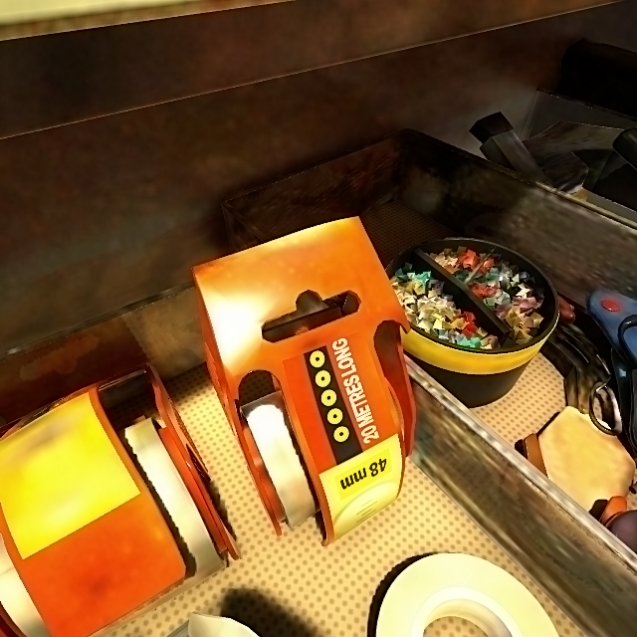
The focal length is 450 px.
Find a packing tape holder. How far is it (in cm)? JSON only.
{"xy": [62, 497], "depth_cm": 10.9}
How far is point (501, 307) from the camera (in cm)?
20.0
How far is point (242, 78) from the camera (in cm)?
9.4
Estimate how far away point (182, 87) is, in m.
0.088
